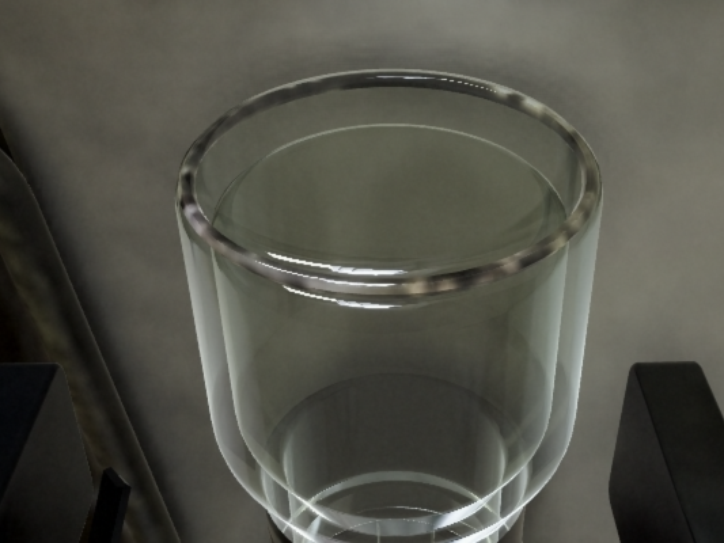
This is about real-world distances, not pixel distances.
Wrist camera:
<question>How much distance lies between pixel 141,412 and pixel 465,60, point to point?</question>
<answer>Approximately 90 millimetres</answer>
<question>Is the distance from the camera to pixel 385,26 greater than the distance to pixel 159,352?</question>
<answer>Nope</answer>
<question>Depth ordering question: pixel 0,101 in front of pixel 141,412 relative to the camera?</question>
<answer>Yep</answer>
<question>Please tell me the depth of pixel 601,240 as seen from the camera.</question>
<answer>Approximately 137 millimetres</answer>
